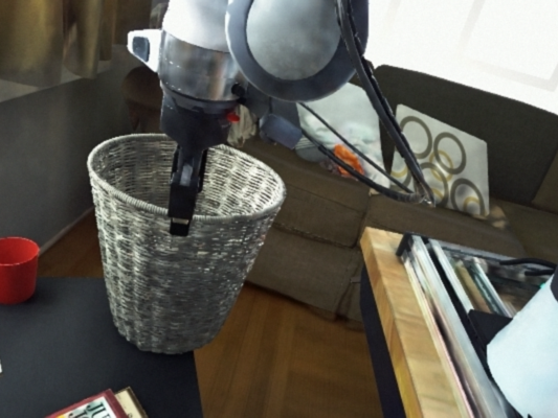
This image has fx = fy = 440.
Depth-wise, how much farther is the spot at [135, 18] than the spot at [538, 353] (inches)?
=> roughly 40.4 inches
What's the depth of the red plastic cup at [15, 268] in this frame (inches)?
=> roughly 26.6 inches
At what distance from the camera does the spot at [483, 392] appear (inches)?
=> roughly 13.5 inches
I want to know how far the grey wicker basket at [150, 332] is from the camera. Answer in inches.
=> roughly 26.1 inches
depth check: the spot at [103, 40] beyond the spot at [147, 382]?
=> yep
Let me know whether the spot at [163, 280] is farther from the camera than 10 inches.
=> yep
Give the depth of the spot at [411, 340] relative to the camera. Answer in inches.
=> roughly 17.0 inches
